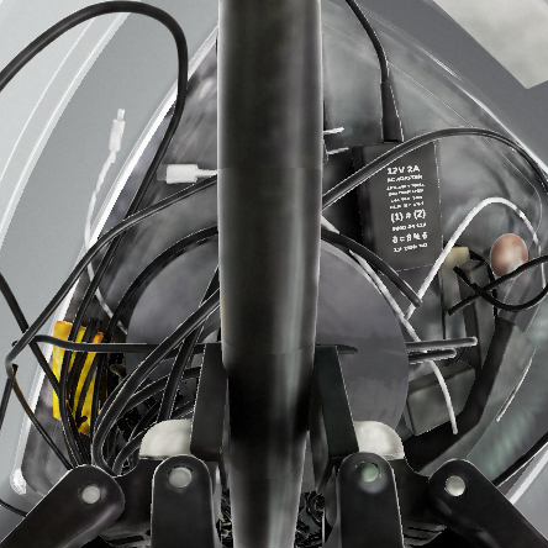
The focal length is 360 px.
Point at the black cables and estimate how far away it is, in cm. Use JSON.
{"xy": [458, 421], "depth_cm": 24.3}
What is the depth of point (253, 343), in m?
0.083
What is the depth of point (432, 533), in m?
0.062
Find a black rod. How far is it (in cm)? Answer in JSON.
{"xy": [280, 178], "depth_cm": 7.1}
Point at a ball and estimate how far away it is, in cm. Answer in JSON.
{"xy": [509, 251], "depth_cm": 20.2}
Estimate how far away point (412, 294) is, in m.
0.180
